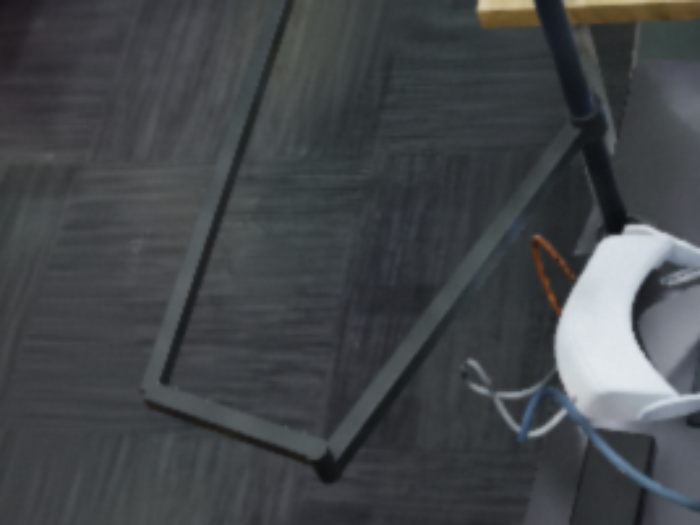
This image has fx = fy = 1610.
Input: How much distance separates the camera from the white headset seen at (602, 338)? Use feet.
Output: approximately 5.6 feet
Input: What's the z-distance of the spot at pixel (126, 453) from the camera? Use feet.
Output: approximately 9.4 feet
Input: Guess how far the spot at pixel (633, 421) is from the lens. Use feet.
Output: approximately 5.8 feet
